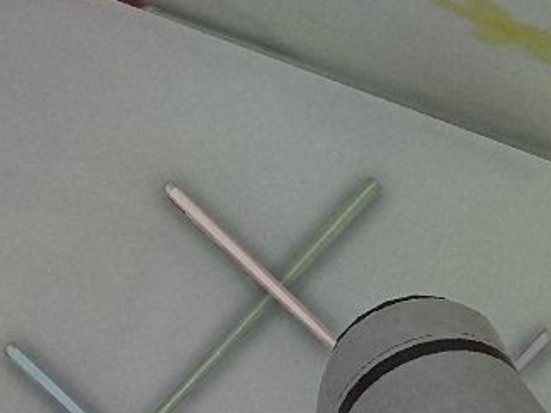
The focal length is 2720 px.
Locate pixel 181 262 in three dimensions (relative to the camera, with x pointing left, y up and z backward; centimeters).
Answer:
(4.3, -2.6, -124.1)

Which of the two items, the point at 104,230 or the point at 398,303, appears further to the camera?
the point at 104,230

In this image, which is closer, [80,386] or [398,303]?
[398,303]

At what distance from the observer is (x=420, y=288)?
1243 mm

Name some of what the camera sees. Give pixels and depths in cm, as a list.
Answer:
- pink chopstick [245,260]: 122.6 cm
- green chopstick [227,340]: 122.8 cm

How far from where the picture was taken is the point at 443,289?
48.95 inches

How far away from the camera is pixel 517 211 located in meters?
1.251

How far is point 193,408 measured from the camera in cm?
123.1

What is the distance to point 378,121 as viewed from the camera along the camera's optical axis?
1255mm

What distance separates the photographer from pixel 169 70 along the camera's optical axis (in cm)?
125.6

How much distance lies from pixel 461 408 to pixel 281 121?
1.726 feet

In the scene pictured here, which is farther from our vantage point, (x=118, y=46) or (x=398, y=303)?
(x=118, y=46)

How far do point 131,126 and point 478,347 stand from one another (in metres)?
0.509

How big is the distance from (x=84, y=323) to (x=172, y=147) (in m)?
0.091

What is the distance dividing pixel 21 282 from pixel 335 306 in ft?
0.469

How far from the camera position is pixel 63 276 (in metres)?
1.239

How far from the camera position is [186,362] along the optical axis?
4.048 ft

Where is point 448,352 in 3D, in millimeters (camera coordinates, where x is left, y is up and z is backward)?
(-48, -41, -757)
